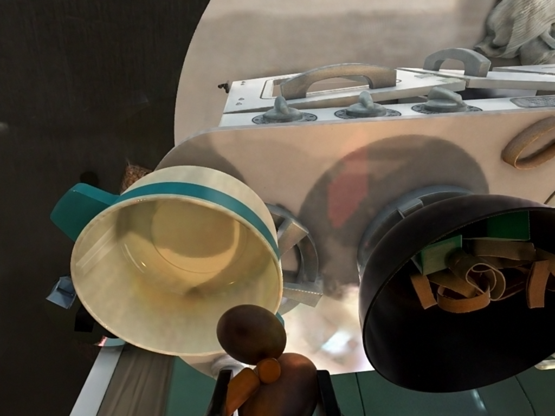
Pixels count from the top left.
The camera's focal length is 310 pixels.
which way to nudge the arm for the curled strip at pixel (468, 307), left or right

Right.

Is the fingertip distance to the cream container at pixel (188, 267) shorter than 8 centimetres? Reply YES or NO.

NO.

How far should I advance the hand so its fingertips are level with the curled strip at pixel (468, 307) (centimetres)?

Approx. 8.4 centimetres.

